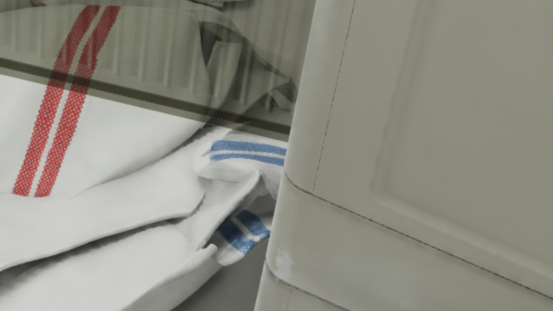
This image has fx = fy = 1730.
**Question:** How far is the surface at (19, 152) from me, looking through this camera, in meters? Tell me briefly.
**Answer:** 1.065 metres.

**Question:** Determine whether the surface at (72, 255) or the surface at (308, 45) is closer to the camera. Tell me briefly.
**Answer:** the surface at (308, 45)

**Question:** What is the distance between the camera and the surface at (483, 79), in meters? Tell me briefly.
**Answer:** About 0.640 metres from the camera.

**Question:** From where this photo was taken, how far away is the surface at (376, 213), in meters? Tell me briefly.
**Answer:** Close to 0.711 metres.

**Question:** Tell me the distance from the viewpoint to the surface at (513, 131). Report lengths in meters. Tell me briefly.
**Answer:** Close to 0.651 metres.

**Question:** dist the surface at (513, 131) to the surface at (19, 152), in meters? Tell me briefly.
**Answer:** roughly 0.483 metres

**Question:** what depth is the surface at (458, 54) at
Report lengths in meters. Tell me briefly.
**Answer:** The depth is 0.637 metres.

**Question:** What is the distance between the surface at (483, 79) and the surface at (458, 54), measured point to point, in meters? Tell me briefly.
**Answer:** About 0.014 metres, straight-line.

